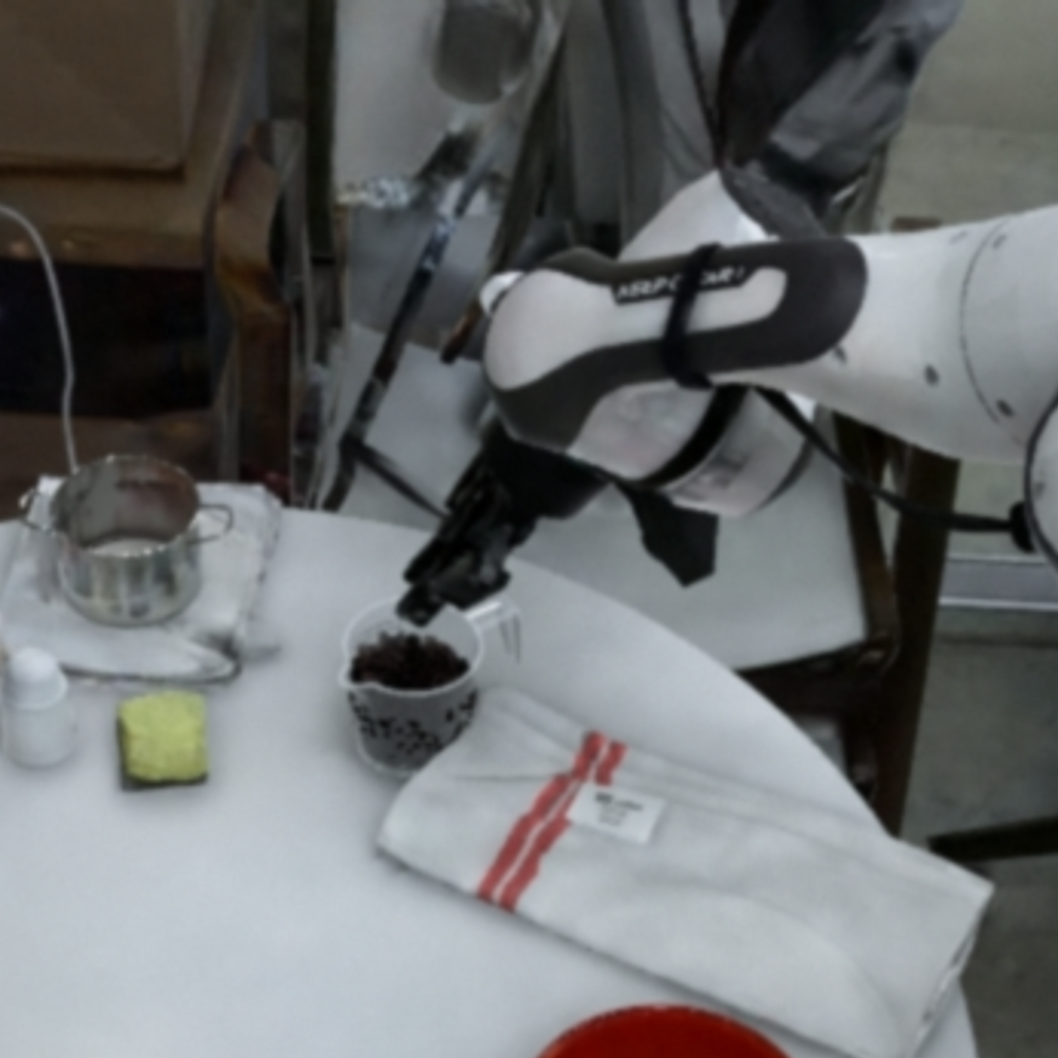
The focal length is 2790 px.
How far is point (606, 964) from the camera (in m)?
1.601
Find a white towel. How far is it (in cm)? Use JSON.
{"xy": [490, 833], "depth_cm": 163.4}
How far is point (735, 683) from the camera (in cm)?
176.0
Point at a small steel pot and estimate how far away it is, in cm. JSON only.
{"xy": [114, 576], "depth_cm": 172.3}
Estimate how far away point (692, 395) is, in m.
1.388
